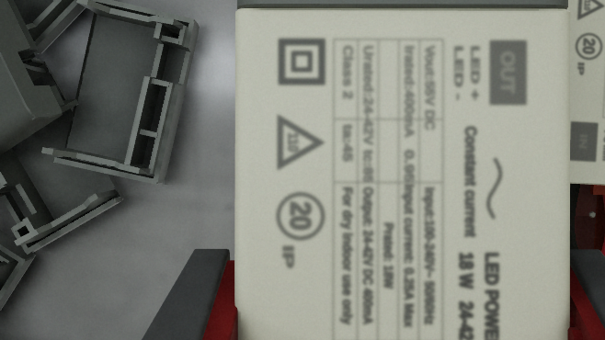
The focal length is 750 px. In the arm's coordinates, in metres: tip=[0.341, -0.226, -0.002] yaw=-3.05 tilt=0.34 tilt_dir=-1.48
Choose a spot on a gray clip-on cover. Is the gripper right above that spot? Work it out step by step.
Gray clip-on cover: at (137, 57)
Where the gripper would land: (391, 308)
Error right in the picture ~ -0.058 m
Error up in the picture ~ 0.046 m
Picture right, in the arm's axes = (cos(yaw), sin(yaw)) = (cos(-3.05), sin(-3.05)) = (-0.996, -0.091)
Picture up, in the arm's axes = (-sin(yaw), cos(yaw)) = (0.091, -0.996)
Move = error right * picture right + error up * picture up = -0.058 * (-0.996, -0.091) + 0.046 * (0.091, -0.996) = (0.062, -0.041) m
New position = tip + move = (0.341, -0.226) + (0.062, -0.041) = (0.403, -0.267) m
Distance to move = sqrt(0.062**2 + (-0.041)**2) = 0.074 m
Lined up (within 0.02 m)? 0.074 >= 0.02, so no
